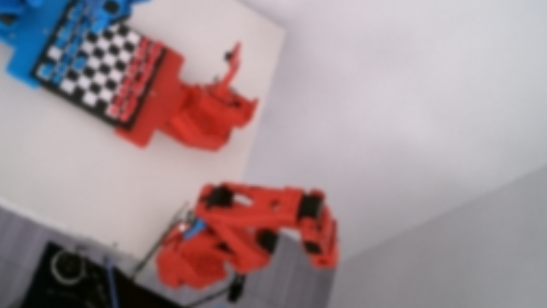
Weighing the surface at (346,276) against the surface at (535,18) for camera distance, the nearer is the surface at (535,18).
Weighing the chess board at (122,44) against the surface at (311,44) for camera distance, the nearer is the chess board at (122,44).
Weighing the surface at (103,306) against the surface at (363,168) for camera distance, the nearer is the surface at (103,306).
